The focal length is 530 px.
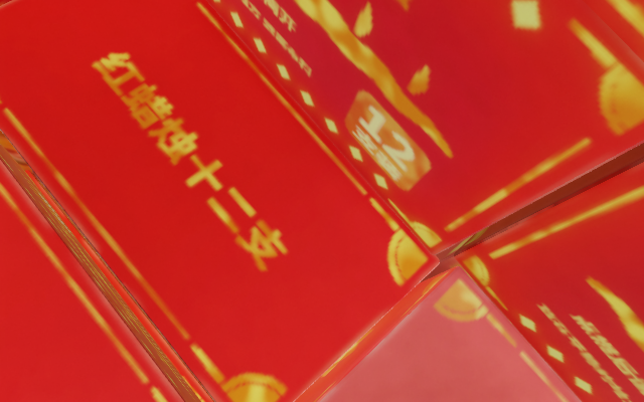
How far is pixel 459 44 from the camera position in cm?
8.3

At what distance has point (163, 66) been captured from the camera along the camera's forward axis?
0.136 meters

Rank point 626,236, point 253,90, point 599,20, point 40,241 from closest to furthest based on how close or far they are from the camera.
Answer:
point 599,20, point 626,236, point 40,241, point 253,90

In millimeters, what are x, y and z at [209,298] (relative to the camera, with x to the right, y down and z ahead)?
(-25, 22, 120)

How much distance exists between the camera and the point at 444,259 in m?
0.147

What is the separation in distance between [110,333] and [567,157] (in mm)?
96

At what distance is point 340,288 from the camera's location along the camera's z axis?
0.417ft

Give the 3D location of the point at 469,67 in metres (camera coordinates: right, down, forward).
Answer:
(0.023, -0.021, 0.084)

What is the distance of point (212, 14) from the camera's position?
0.144 meters

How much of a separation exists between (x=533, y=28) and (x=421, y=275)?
7.4 centimetres

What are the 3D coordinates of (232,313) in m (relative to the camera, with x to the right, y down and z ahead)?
(-0.020, 0.025, 0.120)

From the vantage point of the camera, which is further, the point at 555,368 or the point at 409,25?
the point at 555,368

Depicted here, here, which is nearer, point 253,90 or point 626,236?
point 626,236

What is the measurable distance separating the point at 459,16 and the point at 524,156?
0.025 meters

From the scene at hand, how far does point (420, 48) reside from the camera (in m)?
0.090

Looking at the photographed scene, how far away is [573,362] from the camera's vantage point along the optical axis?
0.122 m

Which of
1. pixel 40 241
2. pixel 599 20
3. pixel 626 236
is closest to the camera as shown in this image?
pixel 599 20

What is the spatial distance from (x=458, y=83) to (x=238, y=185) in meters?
0.062

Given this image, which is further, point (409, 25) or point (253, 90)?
point (253, 90)

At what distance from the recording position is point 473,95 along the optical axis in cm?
8.7

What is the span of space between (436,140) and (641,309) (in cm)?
4.7

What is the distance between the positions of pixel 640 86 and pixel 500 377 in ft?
0.279

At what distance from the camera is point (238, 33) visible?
0.141 meters
